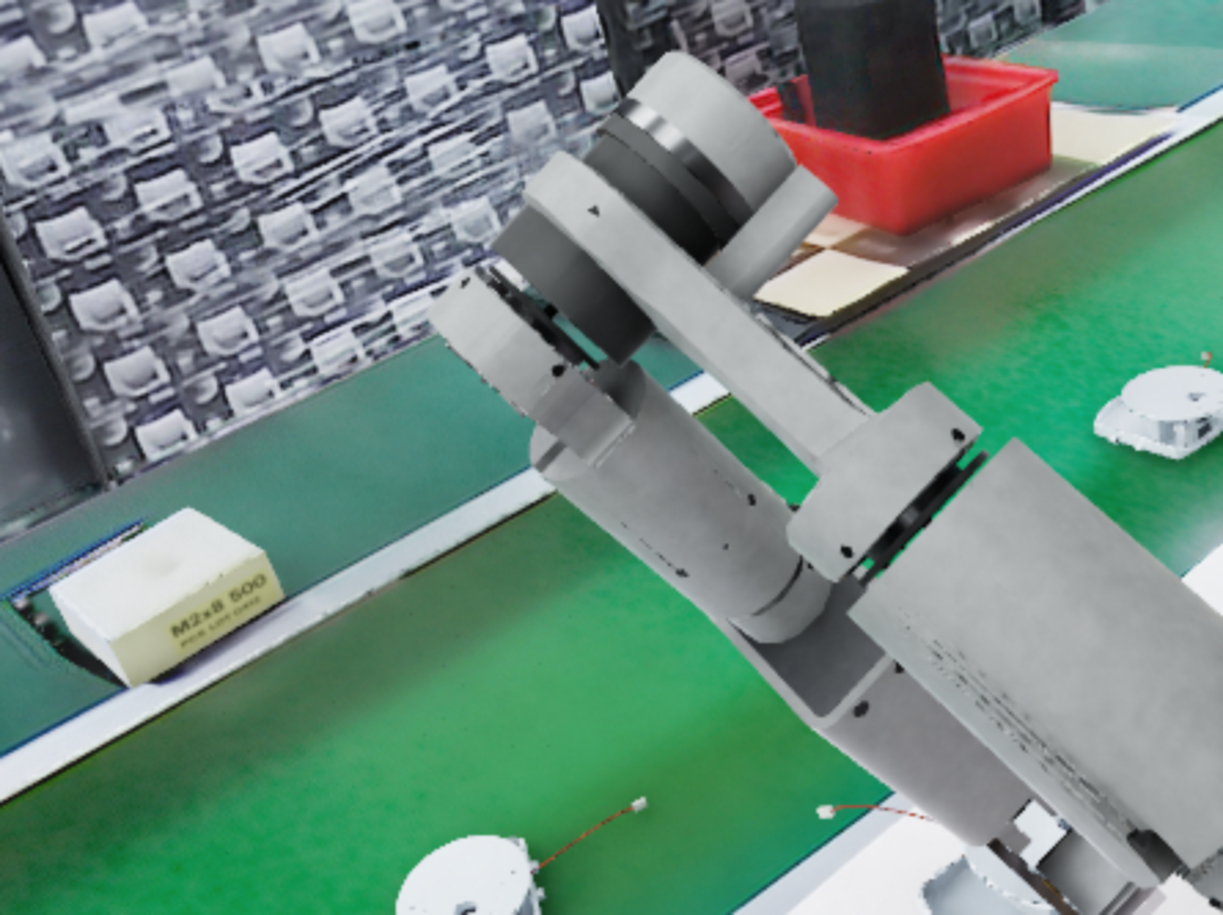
**Question:** How broad is the cream rectangular block at <174, 567>? Report lengths in meters.
**Answer:** 0.139 m

